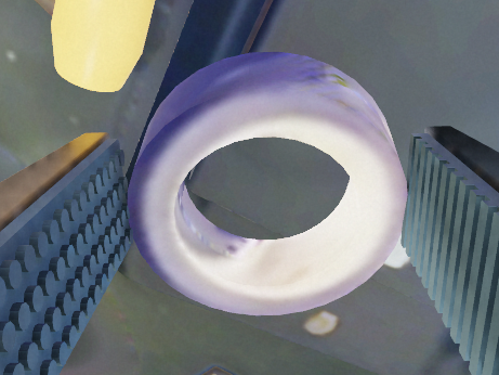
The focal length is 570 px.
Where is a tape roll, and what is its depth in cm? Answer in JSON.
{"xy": [195, 245], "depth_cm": 12.2}
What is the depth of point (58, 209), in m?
0.076
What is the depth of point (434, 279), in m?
0.091
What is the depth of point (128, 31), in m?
0.154
